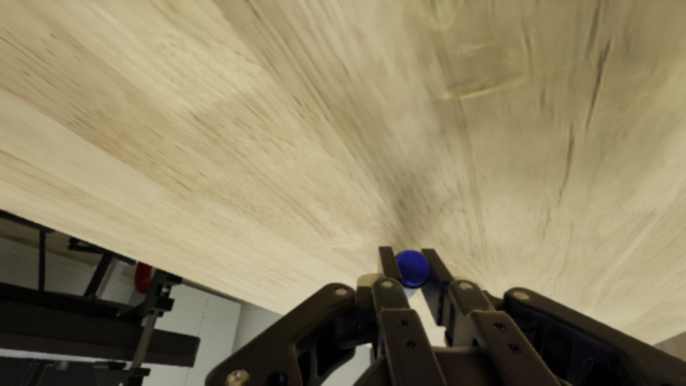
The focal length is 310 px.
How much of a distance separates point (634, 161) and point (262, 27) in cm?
16.2

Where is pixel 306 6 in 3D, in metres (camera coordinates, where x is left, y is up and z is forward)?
(0.011, 0.053, 0.088)

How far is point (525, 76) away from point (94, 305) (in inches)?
19.86

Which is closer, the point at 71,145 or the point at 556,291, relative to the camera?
the point at 71,145

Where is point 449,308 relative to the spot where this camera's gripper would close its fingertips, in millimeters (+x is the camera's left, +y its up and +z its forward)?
(-8, -7, -45)

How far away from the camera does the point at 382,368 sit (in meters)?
0.083

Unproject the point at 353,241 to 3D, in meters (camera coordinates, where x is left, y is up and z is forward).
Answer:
(-0.007, -0.035, 0.225)

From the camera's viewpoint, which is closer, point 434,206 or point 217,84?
point 217,84

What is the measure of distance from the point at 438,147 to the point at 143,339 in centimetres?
41.4

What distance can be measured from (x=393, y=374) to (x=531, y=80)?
10.1 centimetres

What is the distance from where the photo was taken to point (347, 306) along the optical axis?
0.110 meters

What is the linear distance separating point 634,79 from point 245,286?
34.7cm

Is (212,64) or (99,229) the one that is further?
(99,229)

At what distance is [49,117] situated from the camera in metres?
0.133

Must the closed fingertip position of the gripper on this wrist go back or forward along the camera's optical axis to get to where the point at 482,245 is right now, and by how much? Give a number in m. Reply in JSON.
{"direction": "forward", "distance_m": 0.050}

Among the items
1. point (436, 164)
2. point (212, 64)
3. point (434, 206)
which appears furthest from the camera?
point (434, 206)

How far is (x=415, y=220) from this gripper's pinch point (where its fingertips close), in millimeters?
35

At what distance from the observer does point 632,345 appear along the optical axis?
0.089 m

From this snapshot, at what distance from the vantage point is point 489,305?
4.26 inches

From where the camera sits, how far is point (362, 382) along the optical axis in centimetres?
7.9

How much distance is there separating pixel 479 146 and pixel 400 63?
0.055m

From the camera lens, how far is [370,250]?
9.31 inches

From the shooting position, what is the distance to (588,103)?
11.1cm

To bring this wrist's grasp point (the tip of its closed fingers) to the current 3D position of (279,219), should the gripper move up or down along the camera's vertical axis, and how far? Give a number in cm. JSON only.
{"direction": "up", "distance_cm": 2.2}

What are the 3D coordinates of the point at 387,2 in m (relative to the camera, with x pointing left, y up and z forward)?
(-0.012, 0.053, 0.086)

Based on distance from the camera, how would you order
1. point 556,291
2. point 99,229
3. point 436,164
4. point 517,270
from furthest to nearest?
point 556,291 > point 517,270 > point 99,229 > point 436,164

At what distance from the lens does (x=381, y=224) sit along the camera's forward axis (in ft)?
0.655
